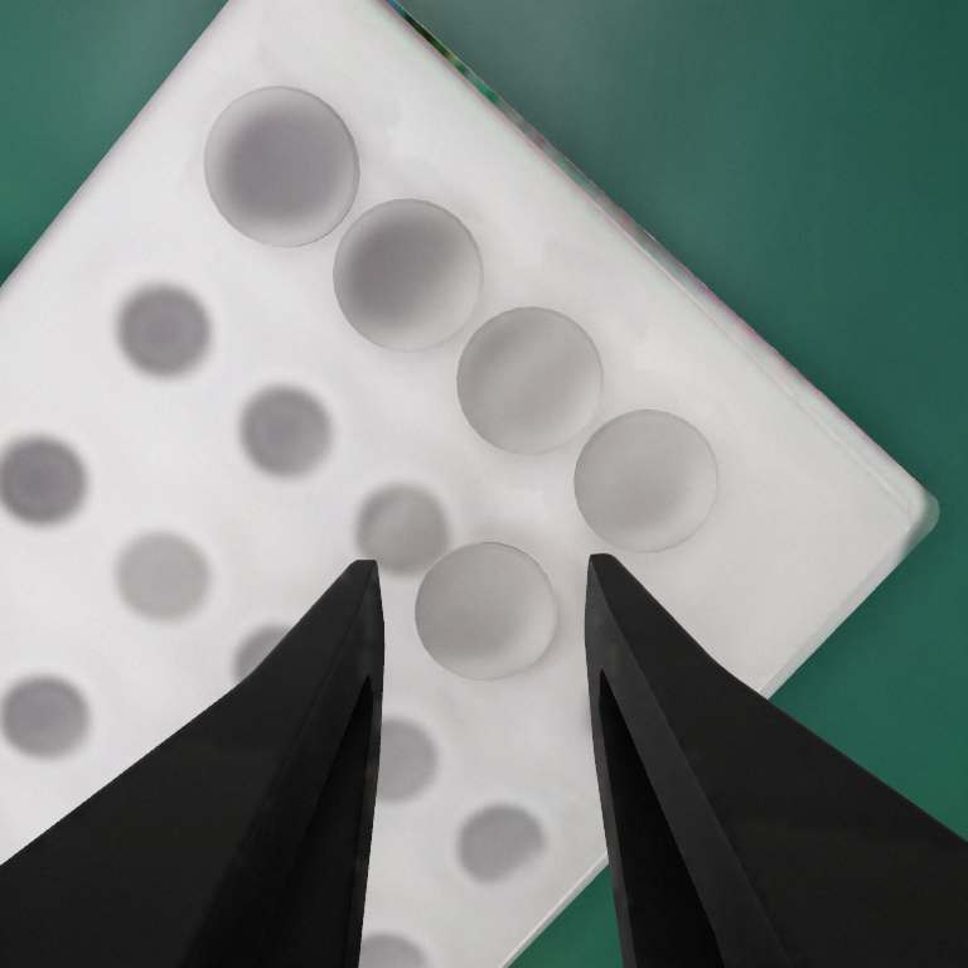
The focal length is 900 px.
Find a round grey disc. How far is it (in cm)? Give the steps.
Location: (460, 601)
Opposite edges: (414, 611), (556, 611)
Size in the image = 556 - 414 = 142 px
Actual size ≈ 2.0 cm
Distance from the camera = focal length × actual size / size in the image = 900 × 2.0 / 142 = 12.7 cm
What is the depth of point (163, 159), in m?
0.117
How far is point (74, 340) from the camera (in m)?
0.120
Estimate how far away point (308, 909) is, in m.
0.094
